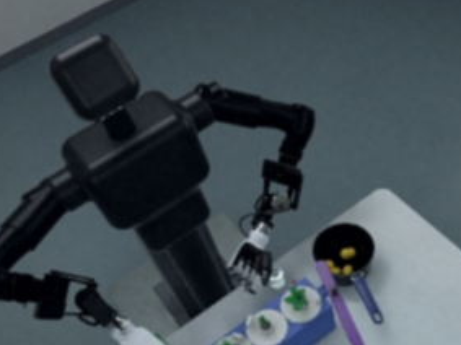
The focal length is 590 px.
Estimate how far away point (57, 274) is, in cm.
136.8
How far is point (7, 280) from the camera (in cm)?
125.5
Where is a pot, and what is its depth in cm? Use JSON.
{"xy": [346, 235], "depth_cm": 171.1}
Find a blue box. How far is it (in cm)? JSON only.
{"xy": [307, 339], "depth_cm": 150.8}
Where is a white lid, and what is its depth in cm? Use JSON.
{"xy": [279, 321], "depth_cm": 146.5}
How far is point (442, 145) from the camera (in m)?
2.891
